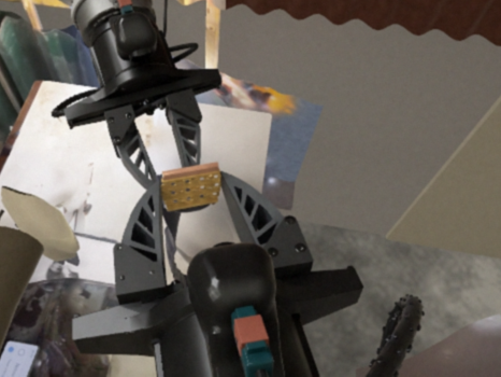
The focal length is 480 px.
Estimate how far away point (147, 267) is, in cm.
24.8
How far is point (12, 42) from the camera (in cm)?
101.3
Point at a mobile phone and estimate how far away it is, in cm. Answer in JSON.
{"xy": [11, 364], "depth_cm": 70.9}
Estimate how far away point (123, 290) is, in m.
0.240
